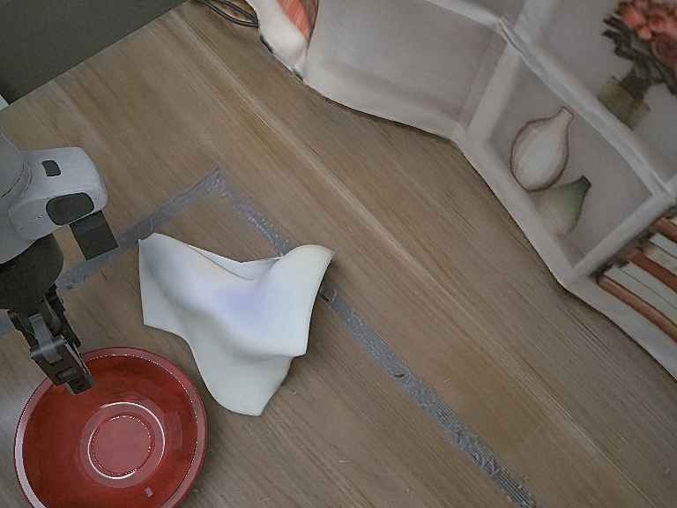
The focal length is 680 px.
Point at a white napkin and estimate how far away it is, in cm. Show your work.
Pixel: (185, 292)
Edges: (225, 408), (236, 261)
Apparent span = √((236 − 225)² + (408 − 261)²) = 147 px
Real span ≈ 14.6 cm
Distance = focal length × real span ÷ apparent span = 680 × 14.6 ÷ 147 = 67.5 cm
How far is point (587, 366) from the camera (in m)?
0.73
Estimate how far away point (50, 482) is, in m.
0.61
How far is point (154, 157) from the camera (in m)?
0.77
